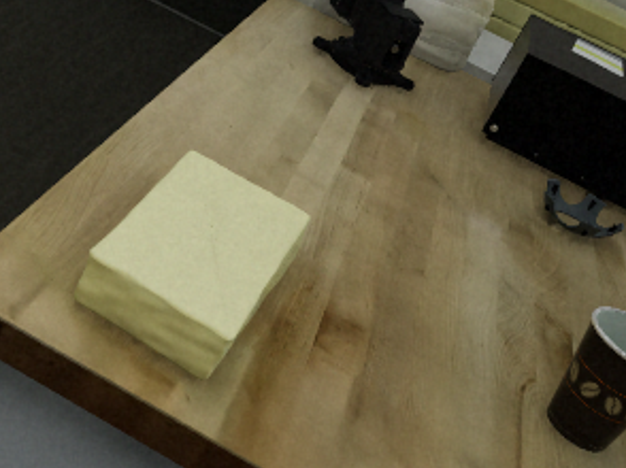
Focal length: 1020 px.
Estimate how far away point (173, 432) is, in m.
0.756
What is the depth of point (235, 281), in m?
0.838
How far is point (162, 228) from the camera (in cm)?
86.8
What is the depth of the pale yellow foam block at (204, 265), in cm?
85.5
